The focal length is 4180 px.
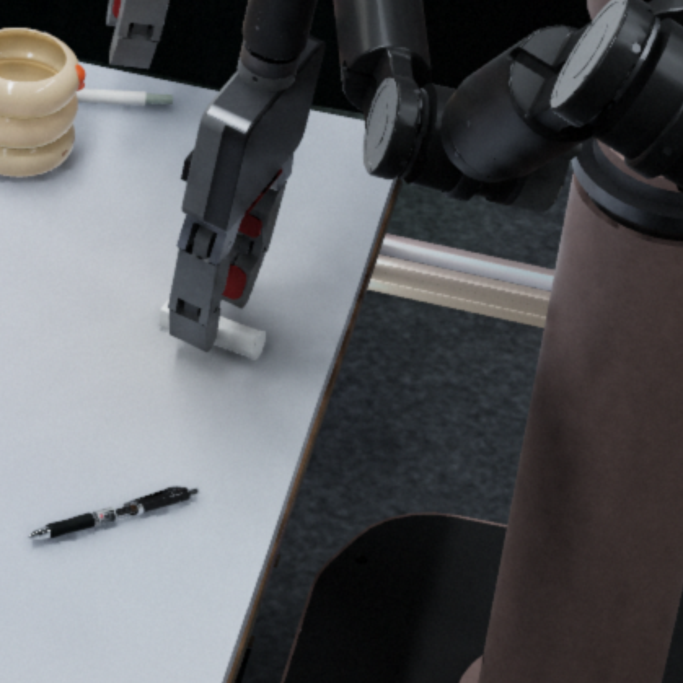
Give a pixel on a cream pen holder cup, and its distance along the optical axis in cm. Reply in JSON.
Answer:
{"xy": [15, 126], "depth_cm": 355.5}

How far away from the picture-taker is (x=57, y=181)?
3.60 metres

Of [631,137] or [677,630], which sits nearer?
[631,137]

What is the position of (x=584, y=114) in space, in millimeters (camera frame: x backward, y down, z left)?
(-2753, -149, -160)

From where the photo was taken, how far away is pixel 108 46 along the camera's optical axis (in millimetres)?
4765

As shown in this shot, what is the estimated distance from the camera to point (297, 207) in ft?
11.85

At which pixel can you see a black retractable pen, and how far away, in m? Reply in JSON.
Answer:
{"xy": [116, 511], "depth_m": 3.262}

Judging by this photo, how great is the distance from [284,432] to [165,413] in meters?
0.10

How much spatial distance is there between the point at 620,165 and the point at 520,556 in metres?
0.42

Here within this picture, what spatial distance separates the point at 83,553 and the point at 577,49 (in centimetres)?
66.4

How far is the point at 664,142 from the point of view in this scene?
2.75 meters

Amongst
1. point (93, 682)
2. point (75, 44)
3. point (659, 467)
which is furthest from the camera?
point (75, 44)

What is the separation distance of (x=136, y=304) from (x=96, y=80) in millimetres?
316

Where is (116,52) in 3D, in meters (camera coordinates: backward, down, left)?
(-3.604, -0.249, 0.194)

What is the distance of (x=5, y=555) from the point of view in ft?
10.58

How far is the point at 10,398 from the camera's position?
3.37 meters

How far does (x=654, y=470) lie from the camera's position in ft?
11.15

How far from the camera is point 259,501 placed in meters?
3.31

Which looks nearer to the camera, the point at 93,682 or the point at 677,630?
the point at 93,682
